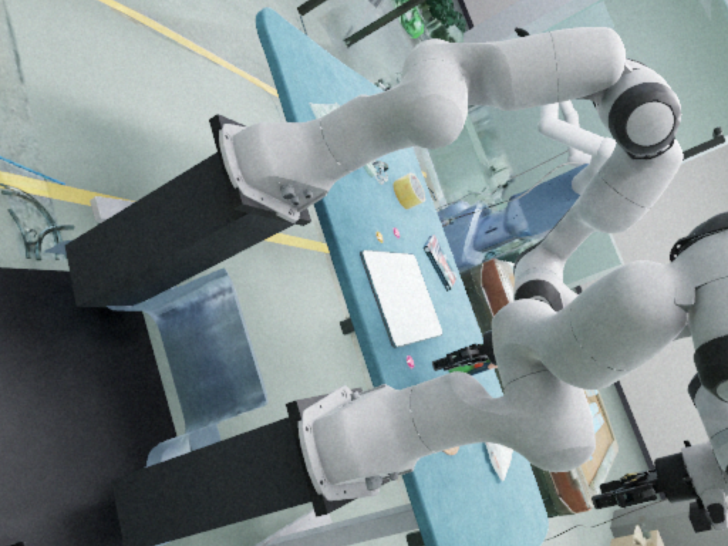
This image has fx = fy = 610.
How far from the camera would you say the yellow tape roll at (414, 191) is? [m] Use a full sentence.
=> The z-distance from the camera to the yellow tape roll at (414, 191) is 1.68 m.
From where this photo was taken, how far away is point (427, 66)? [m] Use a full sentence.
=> Point (427, 66) sits 0.96 m from the camera.
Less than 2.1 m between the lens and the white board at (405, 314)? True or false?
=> true
